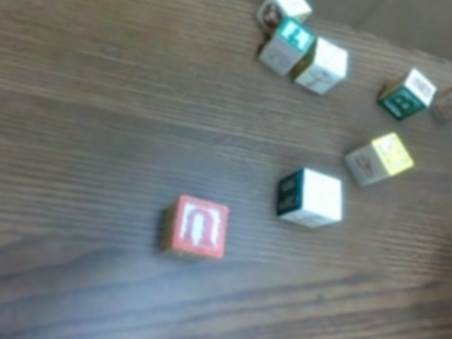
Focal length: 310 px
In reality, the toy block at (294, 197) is 0.041 meters wide.
